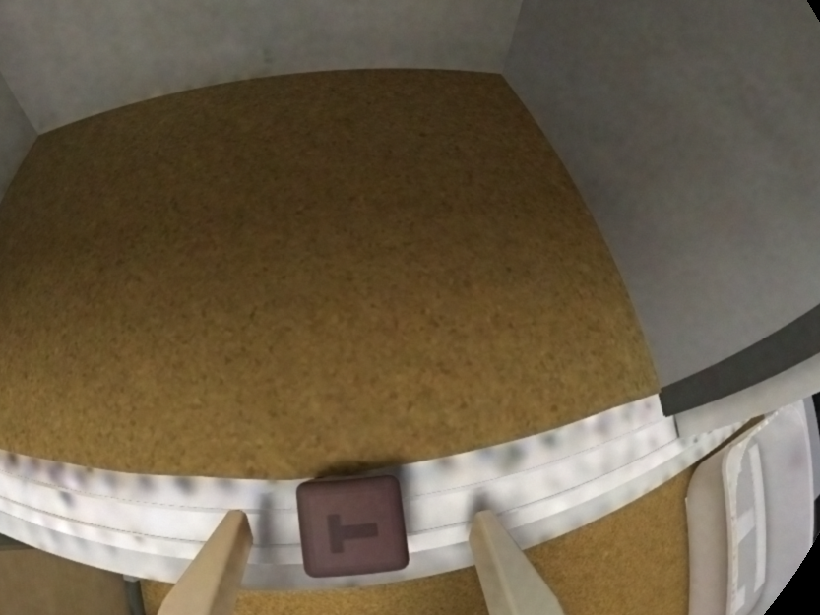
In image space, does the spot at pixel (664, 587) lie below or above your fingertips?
Below
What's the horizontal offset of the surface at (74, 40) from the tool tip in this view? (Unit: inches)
Left 9.3 inches
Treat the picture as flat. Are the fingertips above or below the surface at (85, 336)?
Below
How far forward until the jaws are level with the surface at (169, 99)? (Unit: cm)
19.3 centimetres
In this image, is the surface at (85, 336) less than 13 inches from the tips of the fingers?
Yep
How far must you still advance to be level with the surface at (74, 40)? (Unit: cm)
13.2 centimetres
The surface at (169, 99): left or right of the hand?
Left
